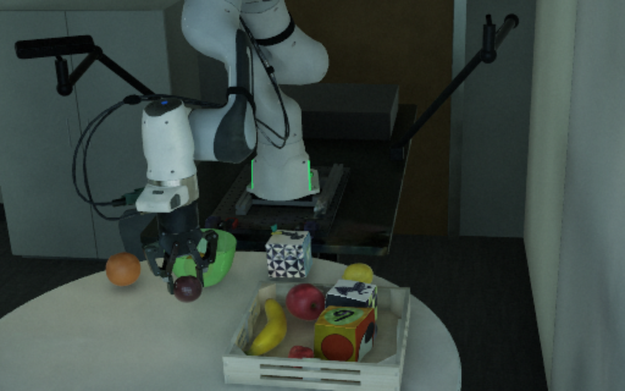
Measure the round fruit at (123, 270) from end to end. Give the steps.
Real size: about 7.0 cm
Endpoints: (123, 251), (123, 285)
Size in the image = 285 - 251 = 34 px
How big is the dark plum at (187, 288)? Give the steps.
Real size: about 5.3 cm
Endpoints: (173, 288), (202, 288)
Size in the image = 202 - 173 = 29 px
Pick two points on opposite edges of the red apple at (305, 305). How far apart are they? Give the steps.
Real size: about 6.8 cm
Endpoints: (305, 283), (305, 319)
Size in the image = 319 - 283 = 36 px
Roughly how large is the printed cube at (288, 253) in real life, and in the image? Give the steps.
Real size: about 10.1 cm
Endpoints: (288, 231), (288, 277)
Size in the image = 277 - 231 = 46 px
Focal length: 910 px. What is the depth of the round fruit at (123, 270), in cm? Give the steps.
Distance from the camera = focal length * real size / size in the image = 910 * 7.0 / 34 = 187.4 cm
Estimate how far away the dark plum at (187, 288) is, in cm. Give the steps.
Distance from the camera = focal length * real size / size in the image = 910 * 5.3 / 29 = 166.3 cm
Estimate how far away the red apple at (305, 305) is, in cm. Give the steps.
Distance from the camera = focal length * real size / size in the image = 910 * 6.8 / 36 = 171.9 cm
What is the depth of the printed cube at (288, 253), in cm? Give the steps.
Distance from the camera = focal length * real size / size in the image = 910 * 10.1 / 46 = 199.8 cm
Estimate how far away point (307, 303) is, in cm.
169.4
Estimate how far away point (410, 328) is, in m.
1.712
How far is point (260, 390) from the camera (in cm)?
153.6
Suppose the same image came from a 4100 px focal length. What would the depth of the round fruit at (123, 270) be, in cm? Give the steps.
Distance from the camera = focal length * real size / size in the image = 4100 * 7.0 / 34 = 844.1 cm
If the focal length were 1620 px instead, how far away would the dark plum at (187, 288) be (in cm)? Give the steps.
Distance from the camera = focal length * real size / size in the image = 1620 * 5.3 / 29 = 296.1 cm
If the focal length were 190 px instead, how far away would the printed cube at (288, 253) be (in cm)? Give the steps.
Distance from the camera = focal length * real size / size in the image = 190 * 10.1 / 46 = 41.7 cm
